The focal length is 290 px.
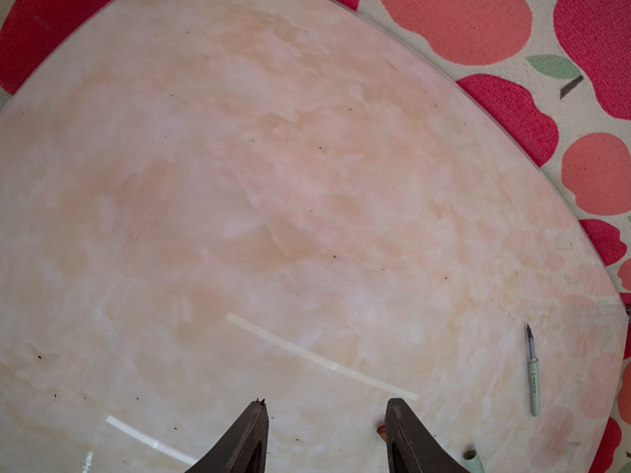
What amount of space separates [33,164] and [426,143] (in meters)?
0.318

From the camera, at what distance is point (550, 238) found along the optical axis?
0.291 meters

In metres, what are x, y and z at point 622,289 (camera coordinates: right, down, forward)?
(0.745, 0.129, 0.423)

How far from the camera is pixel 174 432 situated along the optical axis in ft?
0.456

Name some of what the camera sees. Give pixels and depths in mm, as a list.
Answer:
- light green pen cap (476, 462): 186 mm

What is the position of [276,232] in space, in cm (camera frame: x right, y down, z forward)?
(-2.4, -0.3, 18.4)

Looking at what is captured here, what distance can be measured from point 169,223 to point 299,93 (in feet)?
0.443

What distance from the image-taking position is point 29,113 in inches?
5.34

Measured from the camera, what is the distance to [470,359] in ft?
0.708

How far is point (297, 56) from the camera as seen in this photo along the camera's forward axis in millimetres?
215

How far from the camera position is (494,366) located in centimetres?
22.5

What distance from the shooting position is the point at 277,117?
199 millimetres

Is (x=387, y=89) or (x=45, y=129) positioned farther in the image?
(x=387, y=89)

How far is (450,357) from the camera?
20.9 cm

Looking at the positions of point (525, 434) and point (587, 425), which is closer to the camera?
point (525, 434)

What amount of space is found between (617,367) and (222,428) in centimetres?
80.2

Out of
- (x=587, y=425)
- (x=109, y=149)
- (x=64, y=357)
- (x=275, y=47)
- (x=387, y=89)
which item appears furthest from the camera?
(x=587, y=425)

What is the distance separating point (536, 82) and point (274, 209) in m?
0.338
